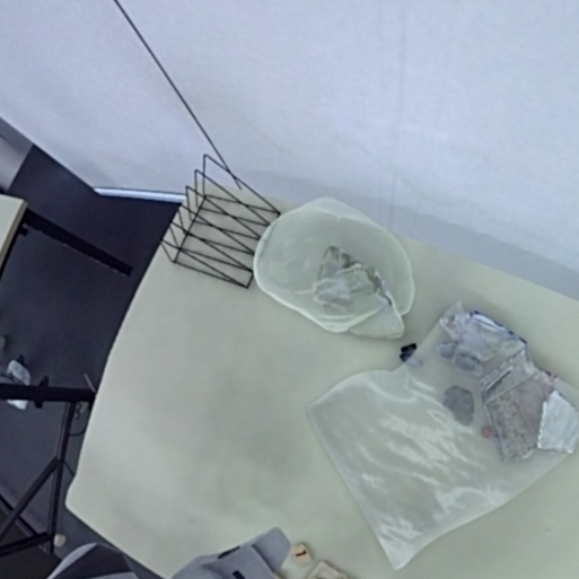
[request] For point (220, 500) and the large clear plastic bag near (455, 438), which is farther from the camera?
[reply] point (220, 500)
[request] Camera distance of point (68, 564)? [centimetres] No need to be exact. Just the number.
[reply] 27
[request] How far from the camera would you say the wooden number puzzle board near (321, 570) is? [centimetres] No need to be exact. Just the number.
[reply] 48
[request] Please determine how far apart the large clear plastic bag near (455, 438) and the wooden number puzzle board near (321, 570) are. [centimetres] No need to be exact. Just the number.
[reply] 33
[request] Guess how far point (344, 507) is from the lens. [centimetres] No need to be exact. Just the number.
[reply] 51
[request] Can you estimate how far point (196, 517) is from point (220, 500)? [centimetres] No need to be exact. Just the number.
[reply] 6
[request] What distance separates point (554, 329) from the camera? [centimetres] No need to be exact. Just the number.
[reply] 51
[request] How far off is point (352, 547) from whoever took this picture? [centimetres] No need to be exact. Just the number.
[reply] 49
